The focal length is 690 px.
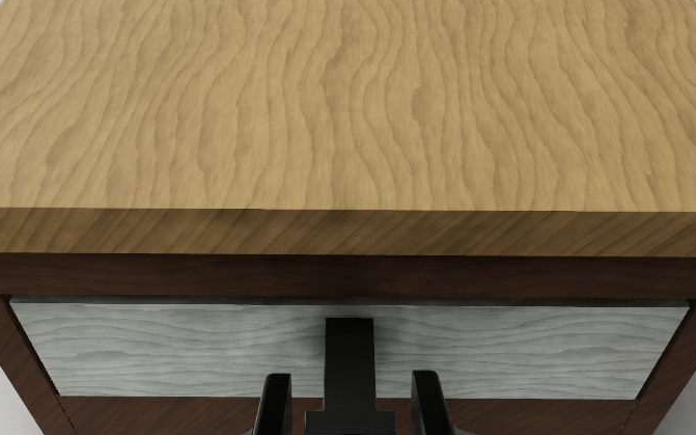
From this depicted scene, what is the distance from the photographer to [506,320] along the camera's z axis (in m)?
0.173

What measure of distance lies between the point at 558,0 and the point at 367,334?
0.111 metres

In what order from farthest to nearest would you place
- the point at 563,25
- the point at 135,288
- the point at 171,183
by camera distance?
the point at 563,25
the point at 135,288
the point at 171,183

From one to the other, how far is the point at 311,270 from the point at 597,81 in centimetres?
8.5

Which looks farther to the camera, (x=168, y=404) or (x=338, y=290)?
(x=168, y=404)

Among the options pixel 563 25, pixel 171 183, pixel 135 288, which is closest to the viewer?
pixel 171 183

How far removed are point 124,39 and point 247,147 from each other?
0.188ft

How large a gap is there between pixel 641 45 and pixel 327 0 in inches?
3.41

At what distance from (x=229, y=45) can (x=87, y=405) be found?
11.4 cm

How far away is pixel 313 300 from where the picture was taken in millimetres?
169

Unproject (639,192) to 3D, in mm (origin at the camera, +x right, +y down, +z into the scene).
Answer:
(60, -5, 144)

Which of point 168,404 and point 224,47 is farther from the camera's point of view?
point 168,404

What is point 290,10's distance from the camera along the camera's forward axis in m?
0.194

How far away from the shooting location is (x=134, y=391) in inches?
7.78

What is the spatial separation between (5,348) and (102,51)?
83 millimetres

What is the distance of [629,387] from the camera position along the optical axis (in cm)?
19.6

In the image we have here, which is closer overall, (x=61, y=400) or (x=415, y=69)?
(x=415, y=69)

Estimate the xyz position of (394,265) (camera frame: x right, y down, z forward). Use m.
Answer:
(0.011, 0.011, 0.159)

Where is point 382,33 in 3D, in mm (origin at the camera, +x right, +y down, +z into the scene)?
(9, -49, 186)

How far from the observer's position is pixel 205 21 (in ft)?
0.622

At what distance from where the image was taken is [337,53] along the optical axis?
179mm

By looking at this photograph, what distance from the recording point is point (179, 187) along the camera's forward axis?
143 mm

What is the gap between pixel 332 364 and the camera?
6.40 inches
